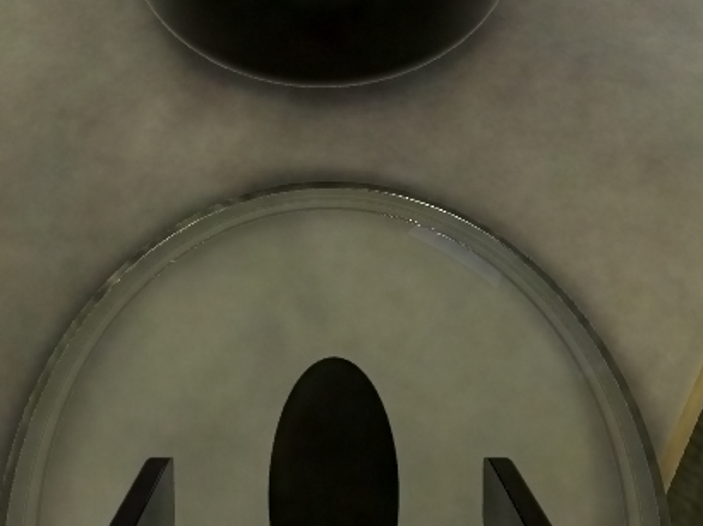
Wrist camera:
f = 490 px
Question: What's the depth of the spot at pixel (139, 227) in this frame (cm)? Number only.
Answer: 22.6

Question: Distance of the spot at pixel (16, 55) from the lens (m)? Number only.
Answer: 0.253

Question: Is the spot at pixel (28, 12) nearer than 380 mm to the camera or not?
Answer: yes

